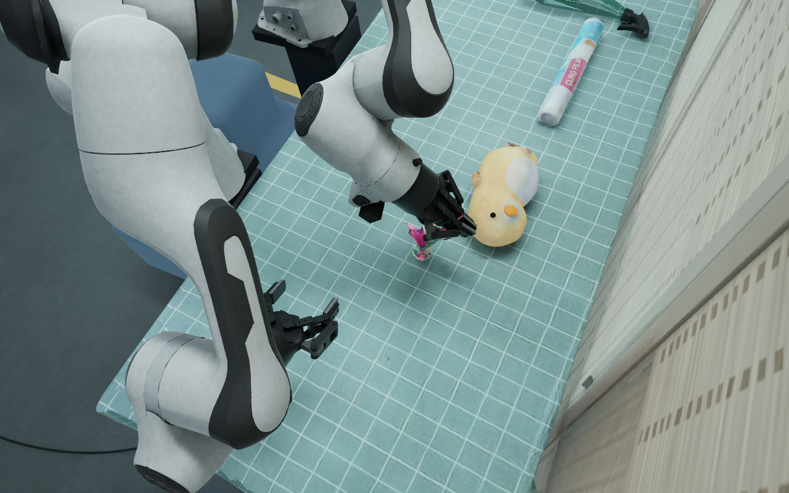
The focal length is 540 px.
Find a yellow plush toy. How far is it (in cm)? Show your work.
Pixel: (505, 185)
Opposite edges: (472, 185), (527, 202)
Span in the image = sqrt((527 - 472)**2 + (202 - 185)**2) = 58 px
Actual span ~ 10.5 cm
Distance = focal length * actual span / span in the image = 540 * 10.5 / 58 = 97.8 cm
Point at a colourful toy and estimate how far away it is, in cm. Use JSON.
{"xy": [425, 254], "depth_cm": 98.3}
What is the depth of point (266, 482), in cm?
85.4
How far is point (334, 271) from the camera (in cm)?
102.0
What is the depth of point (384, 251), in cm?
103.1
